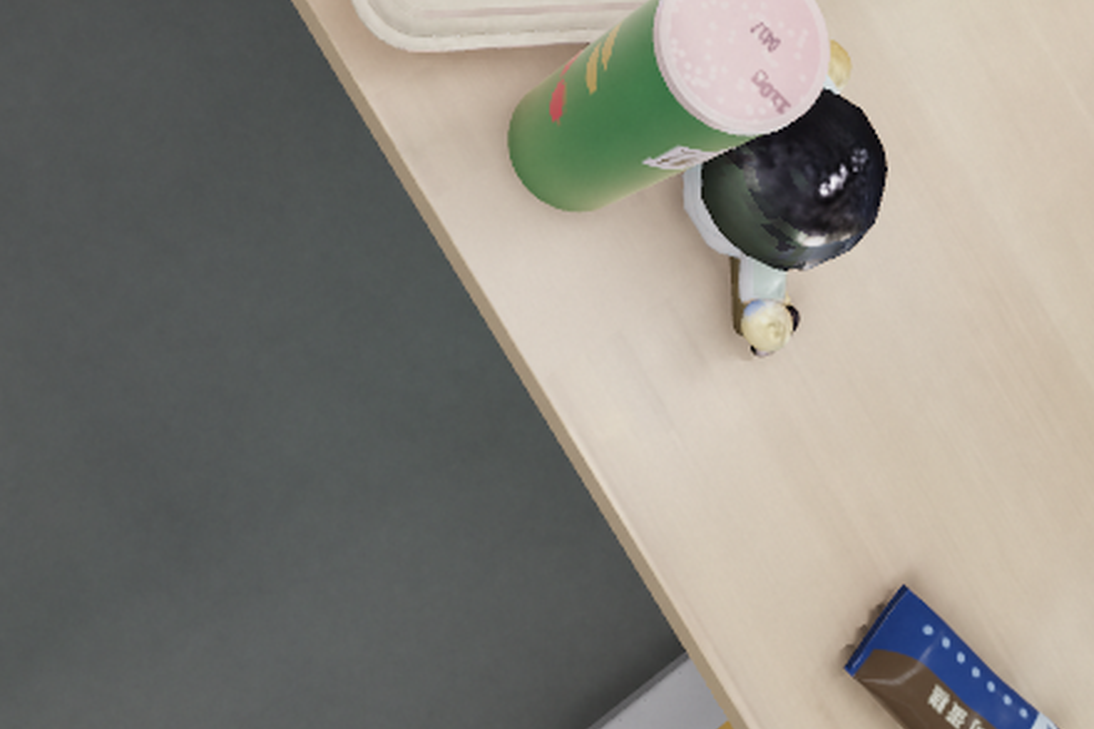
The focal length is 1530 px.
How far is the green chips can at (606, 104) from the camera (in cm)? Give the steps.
Actual span ≈ 6.5 cm
Opposite edges: (576, 54), (656, 184)
Span in the image = √((656 - 576)² + (184 - 54)²) = 153 px
Distance = focal length · actual span / span in the image = 1530 · 6.5 / 153 = 65.0 cm
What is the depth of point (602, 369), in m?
0.730
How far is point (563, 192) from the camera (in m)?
0.708
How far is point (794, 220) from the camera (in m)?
0.641
